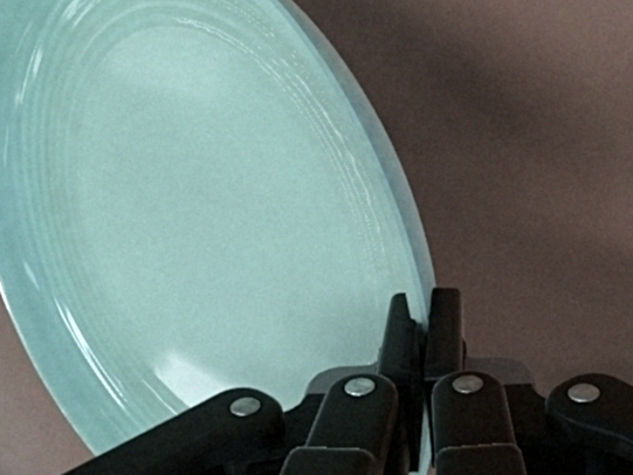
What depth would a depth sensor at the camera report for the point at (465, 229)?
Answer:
Approx. 10.7 inches.
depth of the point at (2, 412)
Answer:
Approx. 27.0 inches.
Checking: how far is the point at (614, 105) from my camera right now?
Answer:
Approx. 8.6 inches.
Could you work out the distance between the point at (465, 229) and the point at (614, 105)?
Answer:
Approx. 2.9 inches.
